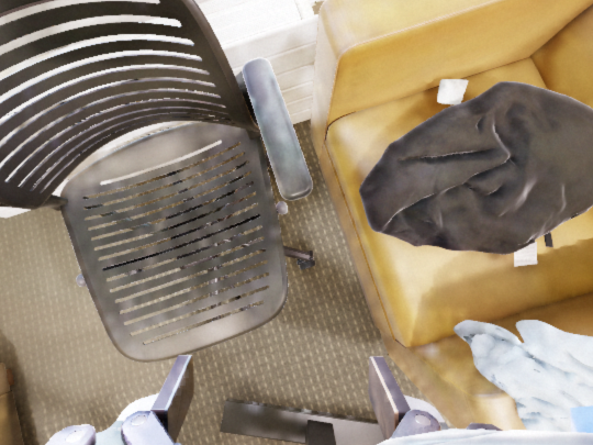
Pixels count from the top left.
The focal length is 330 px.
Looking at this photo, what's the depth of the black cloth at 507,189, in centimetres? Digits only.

61.7

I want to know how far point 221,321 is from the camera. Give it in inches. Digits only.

27.5

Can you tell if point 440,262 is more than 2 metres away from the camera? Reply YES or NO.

NO

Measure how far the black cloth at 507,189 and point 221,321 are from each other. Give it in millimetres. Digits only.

619

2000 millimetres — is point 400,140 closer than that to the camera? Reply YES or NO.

YES

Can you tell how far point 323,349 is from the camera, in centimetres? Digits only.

113.1

